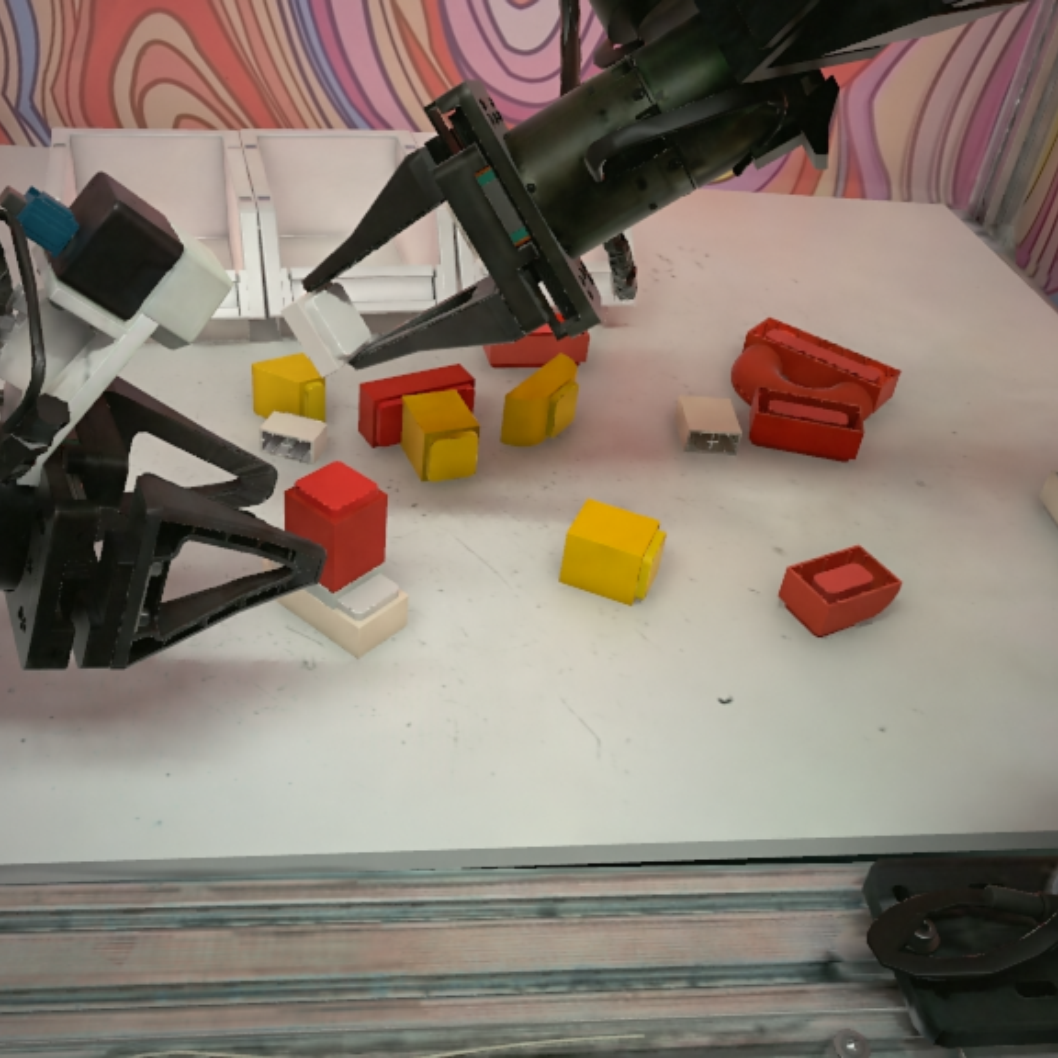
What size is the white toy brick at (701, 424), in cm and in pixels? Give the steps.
True span ≈ 3.8 cm
Edges: (676, 423), (740, 427)
Span in pixels = √((740 − 676)² + (427 − 423)²) = 64 px
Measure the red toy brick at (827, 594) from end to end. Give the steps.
True span ≈ 5.4 cm
Edges: (786, 608), (891, 573)
Span in pixels = √((891 − 786)² + (608 − 573)²) = 111 px
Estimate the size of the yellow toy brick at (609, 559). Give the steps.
True span ≈ 4.4 cm
Edges: (598, 594), (626, 510)
Span in pixels = √((626 − 598)² + (594 − 510)²) = 89 px
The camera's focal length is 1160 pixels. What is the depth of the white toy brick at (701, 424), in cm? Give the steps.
Distance from the camera = focal length × true span ÷ span in pixels = 1160 × 3.8 ÷ 64 = 68.9 cm
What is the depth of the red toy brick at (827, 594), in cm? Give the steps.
Distance from the camera = focal length × true span ÷ span in pixels = 1160 × 5.4 ÷ 111 = 56.4 cm
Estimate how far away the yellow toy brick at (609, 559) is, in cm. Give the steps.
Distance from the camera = focal length × true span ÷ span in pixels = 1160 × 4.4 ÷ 89 = 57.3 cm
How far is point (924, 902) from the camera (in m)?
0.420
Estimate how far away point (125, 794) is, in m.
0.448
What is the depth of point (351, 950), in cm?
41.0
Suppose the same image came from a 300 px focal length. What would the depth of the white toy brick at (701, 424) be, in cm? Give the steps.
Distance from the camera = focal length × true span ÷ span in pixels = 300 × 3.8 ÷ 64 = 17.8 cm
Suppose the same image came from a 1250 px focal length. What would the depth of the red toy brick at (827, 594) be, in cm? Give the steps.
Distance from the camera = focal length × true span ÷ span in pixels = 1250 × 5.4 ÷ 111 = 60.8 cm
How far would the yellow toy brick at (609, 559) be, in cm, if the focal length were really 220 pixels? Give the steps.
Distance from the camera = focal length × true span ÷ span in pixels = 220 × 4.4 ÷ 89 = 10.9 cm
